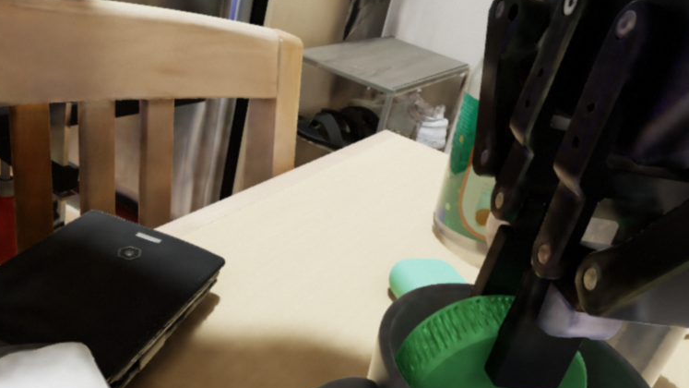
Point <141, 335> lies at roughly 25.7 centimeters from the camera.
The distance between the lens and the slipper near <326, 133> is 164.4 centimeters.
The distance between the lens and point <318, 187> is 48.7 centimeters.
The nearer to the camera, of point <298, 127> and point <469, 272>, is point <469, 272>.
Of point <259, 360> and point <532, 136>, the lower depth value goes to point <532, 136>.
